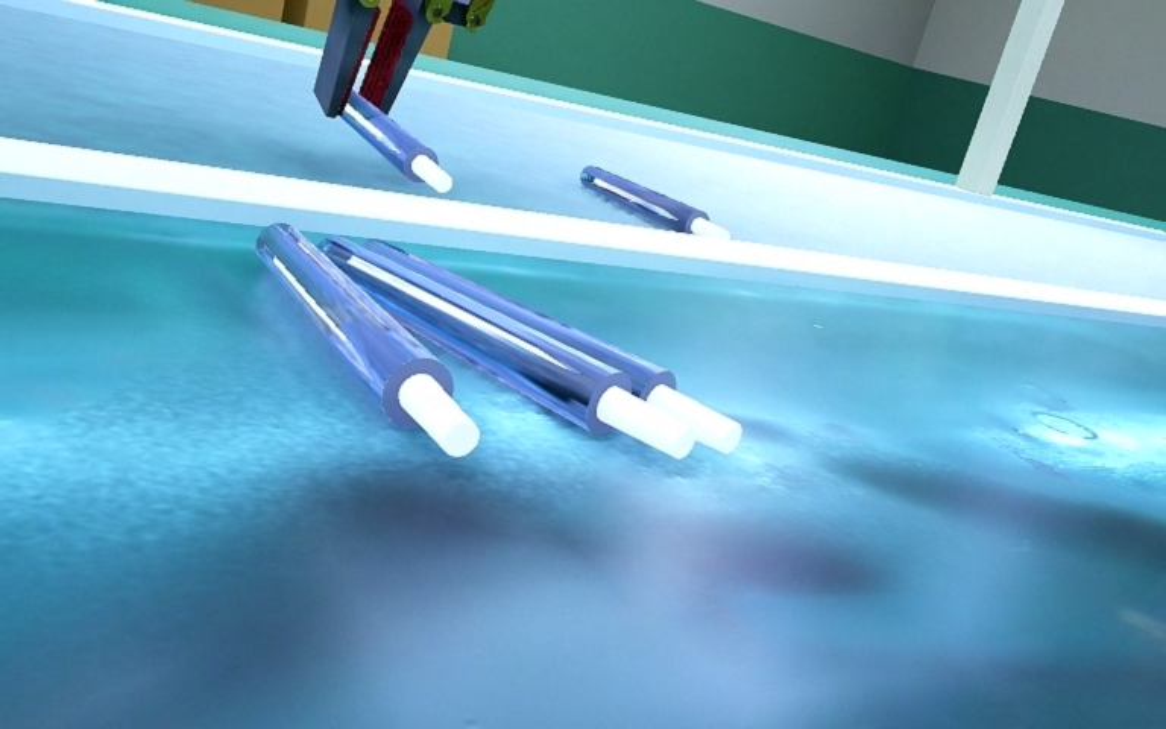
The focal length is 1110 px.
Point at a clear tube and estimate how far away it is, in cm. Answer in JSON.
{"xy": [381, 368], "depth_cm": 23.3}
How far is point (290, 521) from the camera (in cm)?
18.6
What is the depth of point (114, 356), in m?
0.232
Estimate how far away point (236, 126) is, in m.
0.553
